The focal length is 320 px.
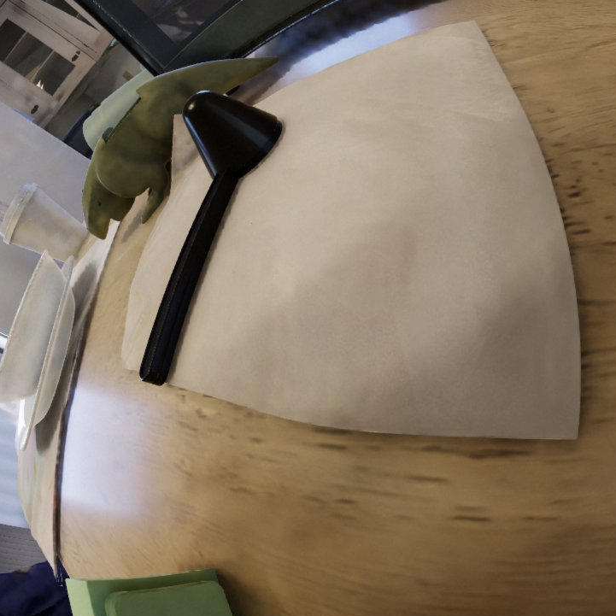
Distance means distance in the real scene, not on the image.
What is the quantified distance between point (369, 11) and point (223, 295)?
20.6 cm

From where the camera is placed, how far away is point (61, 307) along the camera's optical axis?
16.5 cm

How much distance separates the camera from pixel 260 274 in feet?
0.266

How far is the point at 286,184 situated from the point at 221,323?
1.78 inches

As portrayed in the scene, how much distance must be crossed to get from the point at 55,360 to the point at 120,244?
95 millimetres

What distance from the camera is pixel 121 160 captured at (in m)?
0.147

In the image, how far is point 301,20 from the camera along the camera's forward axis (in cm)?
12.4

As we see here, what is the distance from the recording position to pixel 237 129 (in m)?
0.100

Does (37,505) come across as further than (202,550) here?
Yes

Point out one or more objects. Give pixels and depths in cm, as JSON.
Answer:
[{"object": "napkin", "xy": [451, 325], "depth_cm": 4.8}, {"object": "white plate", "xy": [35, 410], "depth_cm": 14.4}, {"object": "black utensil", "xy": [259, 158], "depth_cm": 10.7}, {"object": "white cup", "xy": [62, 233], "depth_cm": 32.9}]

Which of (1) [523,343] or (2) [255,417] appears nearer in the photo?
(1) [523,343]

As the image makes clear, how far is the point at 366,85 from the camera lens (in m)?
0.093

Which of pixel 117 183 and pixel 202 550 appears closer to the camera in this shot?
pixel 202 550

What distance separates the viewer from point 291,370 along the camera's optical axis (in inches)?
2.50

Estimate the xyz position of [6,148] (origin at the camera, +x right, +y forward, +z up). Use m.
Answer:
(-1.347, 0.848, 0.719)

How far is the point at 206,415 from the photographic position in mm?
77

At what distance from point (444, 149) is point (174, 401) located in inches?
3.88

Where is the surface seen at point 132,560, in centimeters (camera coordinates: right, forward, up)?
(-6.0, 7.3, -8.4)
